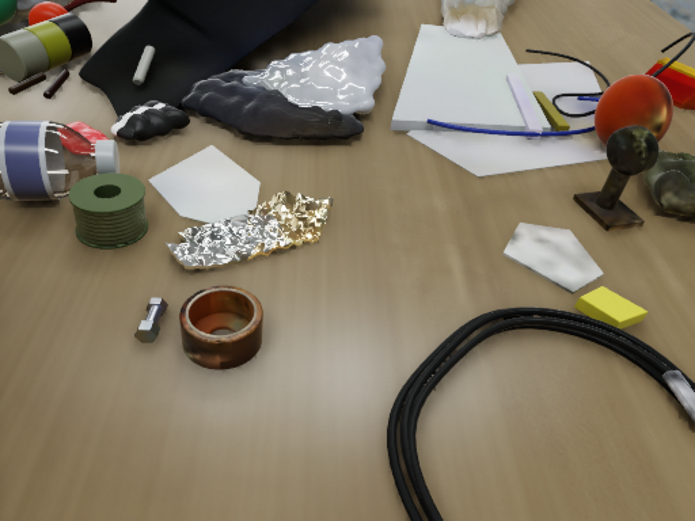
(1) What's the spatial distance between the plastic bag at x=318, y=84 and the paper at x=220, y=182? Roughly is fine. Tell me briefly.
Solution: distance from the plastic bag at x=318, y=84 to the paper at x=220, y=182 is roughly 0.17m
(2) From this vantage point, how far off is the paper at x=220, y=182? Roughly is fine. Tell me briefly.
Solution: The paper at x=220, y=182 lies at roughly 0.50m from the camera.
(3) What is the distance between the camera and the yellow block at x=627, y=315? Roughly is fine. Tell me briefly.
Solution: Relative to the camera, the yellow block at x=627, y=315 sits at a depth of 0.40m.
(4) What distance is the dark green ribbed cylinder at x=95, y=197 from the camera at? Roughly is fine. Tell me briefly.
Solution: From the viewpoint of this photo, the dark green ribbed cylinder at x=95, y=197 is 0.41m away.
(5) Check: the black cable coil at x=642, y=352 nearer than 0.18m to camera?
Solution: no
